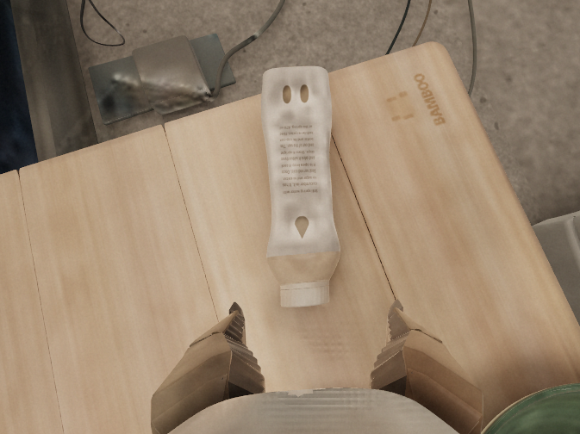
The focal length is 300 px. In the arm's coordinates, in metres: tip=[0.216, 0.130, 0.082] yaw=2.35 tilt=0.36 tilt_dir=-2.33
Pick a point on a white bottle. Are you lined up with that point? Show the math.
White bottle: pixel (293, 245)
Where the gripper would land: (317, 311)
Gap right in the image ~ -0.017 m
Gap up in the image ~ 0.052 m
Image right, in the arm's axes = (cos(yaw), sin(yaw)) = (cos(2.35), sin(2.35)) = (-0.703, 0.711)
Image up, in the arm's axes = (-sin(yaw), cos(yaw)) = (-0.711, -0.703)
Move = gap right * image right + gap up * image up = -0.017 * (-0.703, 0.711) + 0.052 * (-0.711, -0.703) = (-0.025, -0.049) m
New position = tip + move = (0.216, 0.130) + (-0.025, -0.049) = (0.191, 0.081) m
Length of the move = sqrt((-0.025)**2 + (-0.049)**2) = 0.055 m
Lined up (within 0.02 m)? 0.055 >= 0.02, so no
